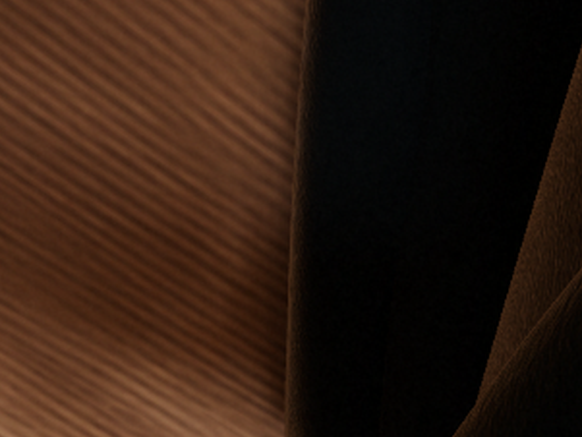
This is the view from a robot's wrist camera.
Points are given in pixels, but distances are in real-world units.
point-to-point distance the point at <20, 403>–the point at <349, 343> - 5.5 centimetres.
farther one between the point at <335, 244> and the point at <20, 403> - The point at <20, 403>.
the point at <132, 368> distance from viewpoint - 20.0 centimetres.
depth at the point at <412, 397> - 17.6 centimetres.
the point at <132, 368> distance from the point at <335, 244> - 4.5 centimetres.
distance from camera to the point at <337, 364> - 18.0 centimetres.
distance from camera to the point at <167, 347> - 19.7 centimetres.
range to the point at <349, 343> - 17.8 centimetres.
